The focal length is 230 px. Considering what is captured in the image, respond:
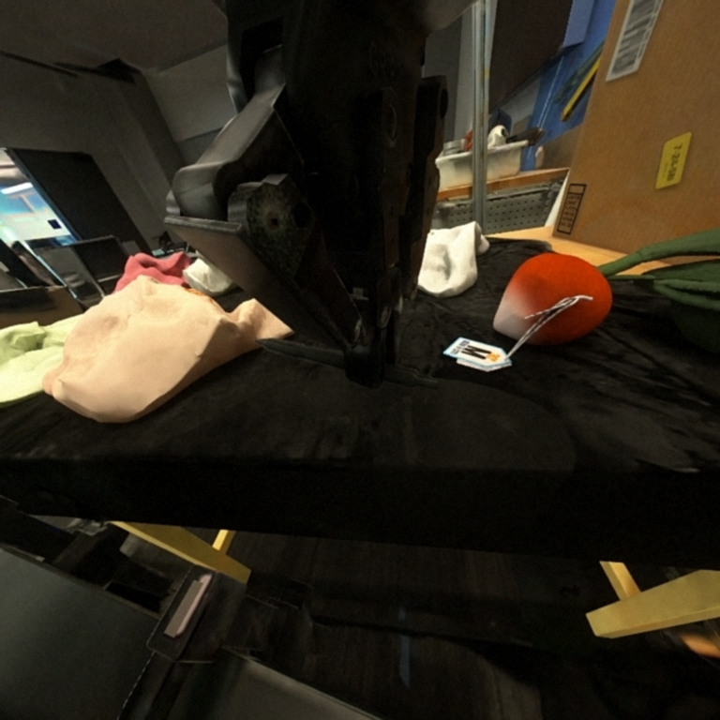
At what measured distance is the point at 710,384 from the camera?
15.0 centimetres

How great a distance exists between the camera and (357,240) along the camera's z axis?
0.08m

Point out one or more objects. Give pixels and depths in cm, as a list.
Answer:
- peach cloth (154, 336): 21.9 cm
- grey rail (480, 107): 77.9 cm
- red plush toy (544, 301): 17.2 cm

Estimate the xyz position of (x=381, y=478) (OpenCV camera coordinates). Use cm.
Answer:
(1.4, 7.7, 15.0)

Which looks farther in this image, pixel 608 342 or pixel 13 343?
pixel 13 343

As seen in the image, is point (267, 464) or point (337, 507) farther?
point (337, 507)

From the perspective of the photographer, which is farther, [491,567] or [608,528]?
[491,567]

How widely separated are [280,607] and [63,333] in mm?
477

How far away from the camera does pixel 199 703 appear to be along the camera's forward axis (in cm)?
10.6

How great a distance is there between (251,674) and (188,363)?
0.709ft

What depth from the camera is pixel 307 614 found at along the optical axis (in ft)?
0.60

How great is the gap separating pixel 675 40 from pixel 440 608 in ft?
3.88

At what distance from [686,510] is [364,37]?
258 millimetres

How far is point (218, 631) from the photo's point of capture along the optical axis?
0.10 meters

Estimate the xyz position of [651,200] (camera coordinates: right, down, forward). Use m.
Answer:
(0.386, -0.212, 0.307)

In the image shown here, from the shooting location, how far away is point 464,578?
726 millimetres

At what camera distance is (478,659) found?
603mm

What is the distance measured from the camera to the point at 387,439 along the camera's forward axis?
0.15 metres
